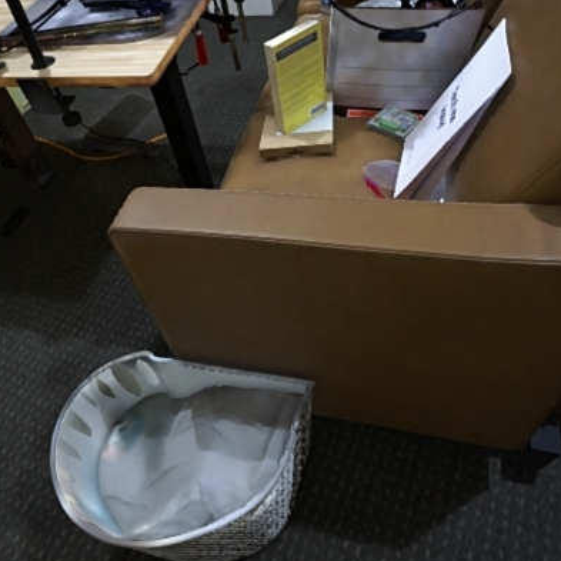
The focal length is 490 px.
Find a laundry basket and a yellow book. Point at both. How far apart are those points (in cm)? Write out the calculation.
Laundry basket: pixel (163, 486), depth ~ 94.9 cm
Yellow book: pixel (304, 50), depth ~ 103.6 cm
Offset across the image ~ 92.1 cm
Depth offset = 103.6 - 94.9 = 8.7 cm
Straight-line distance = sqrt(offset across the image**2 + depth offset**2) = sqrt(92.1**2 + 8.7**2) = 92.5 cm
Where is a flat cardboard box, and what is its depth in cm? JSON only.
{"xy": [313, 130], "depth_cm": 111.3}
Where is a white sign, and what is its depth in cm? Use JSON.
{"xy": [453, 123], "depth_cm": 86.3}
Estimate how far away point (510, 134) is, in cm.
70.6
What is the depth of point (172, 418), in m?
1.06
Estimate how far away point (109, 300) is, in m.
1.57
